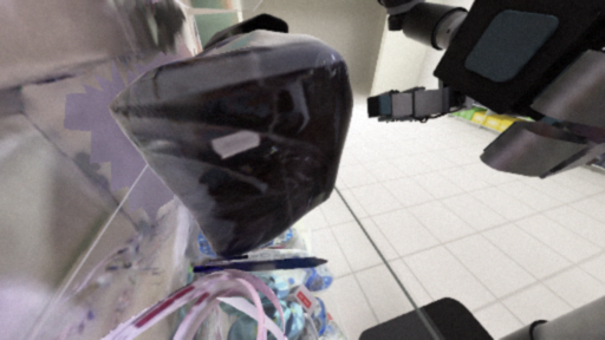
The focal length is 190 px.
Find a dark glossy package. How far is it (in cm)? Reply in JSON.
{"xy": [260, 163], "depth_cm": 13.3}
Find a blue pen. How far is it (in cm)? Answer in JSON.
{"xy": [242, 267], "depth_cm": 17.9}
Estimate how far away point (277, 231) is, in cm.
20.2
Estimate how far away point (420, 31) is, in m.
0.292
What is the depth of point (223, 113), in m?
0.097
